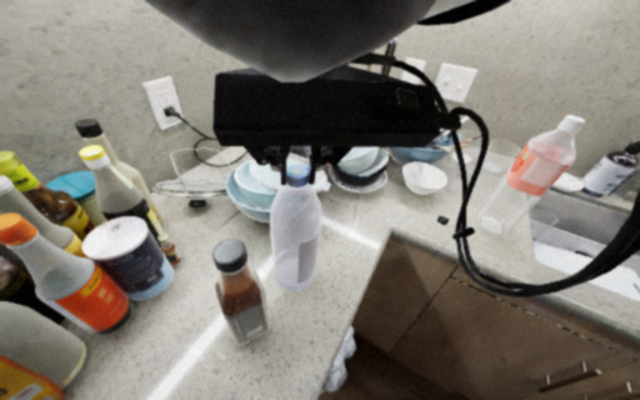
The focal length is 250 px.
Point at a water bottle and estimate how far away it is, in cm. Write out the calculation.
Position in the image: (288, 229)
Edges: (271, 236), (319, 236)
Size in pixels = 319 - 271 = 48 px
Actual size ~ 7.4 cm
Depth = focal length * actual size / size in pixels = 250 * 7.4 / 48 = 38.5 cm
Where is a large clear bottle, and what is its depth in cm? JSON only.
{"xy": [510, 204], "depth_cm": 59.6}
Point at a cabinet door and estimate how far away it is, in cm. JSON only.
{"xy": [519, 361], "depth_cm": 74.5}
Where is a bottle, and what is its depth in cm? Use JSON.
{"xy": [236, 289], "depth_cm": 33.1}
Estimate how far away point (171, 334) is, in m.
0.430
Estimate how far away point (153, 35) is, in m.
0.544
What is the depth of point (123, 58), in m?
0.511
